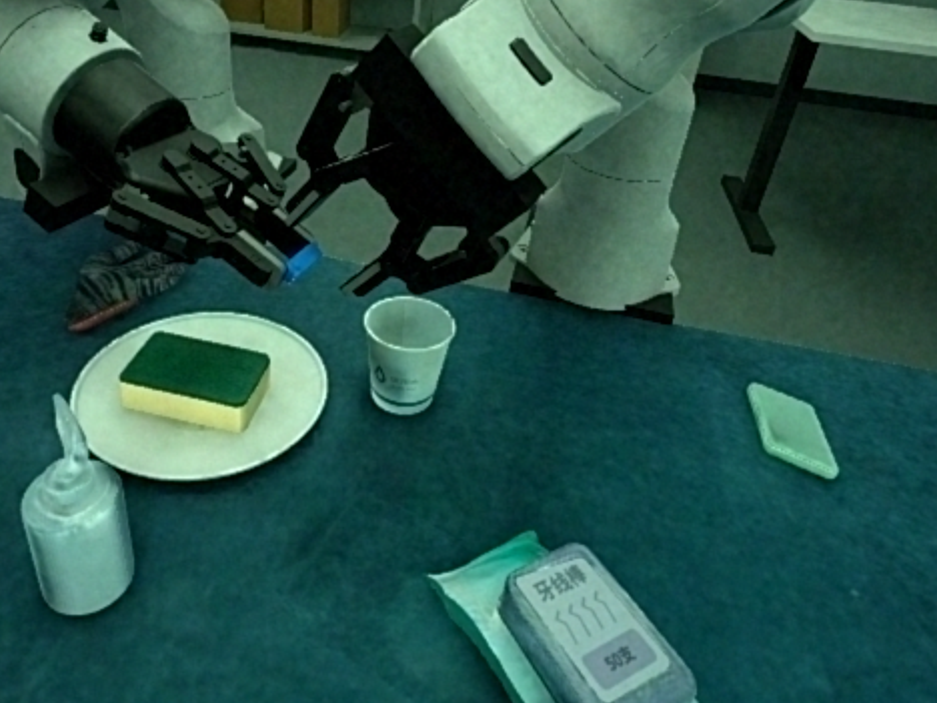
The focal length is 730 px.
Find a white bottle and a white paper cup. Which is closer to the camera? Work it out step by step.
White bottle: at (75, 579), depth ≈ 42.0 cm
White paper cup: at (393, 333), depth ≈ 63.7 cm
Compare the depths: 42.0 < 63.7
Answer: white bottle
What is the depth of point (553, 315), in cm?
75.6
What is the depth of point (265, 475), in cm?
54.2
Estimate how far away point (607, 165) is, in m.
0.70
